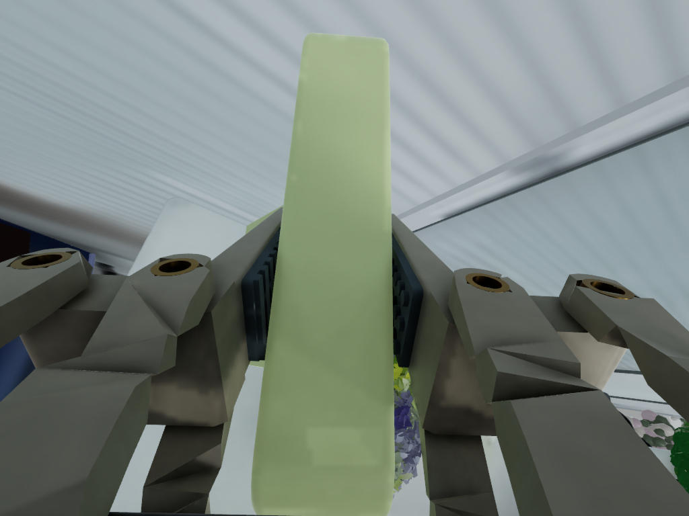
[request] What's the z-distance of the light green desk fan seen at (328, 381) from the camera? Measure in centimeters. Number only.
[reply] 5.4
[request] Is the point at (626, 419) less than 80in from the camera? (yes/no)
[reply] yes
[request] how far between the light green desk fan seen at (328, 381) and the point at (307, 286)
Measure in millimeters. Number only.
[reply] 20
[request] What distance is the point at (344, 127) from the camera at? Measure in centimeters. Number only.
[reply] 7.3
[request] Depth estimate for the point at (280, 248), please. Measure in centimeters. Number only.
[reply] 6.3
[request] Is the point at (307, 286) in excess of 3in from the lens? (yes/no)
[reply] no
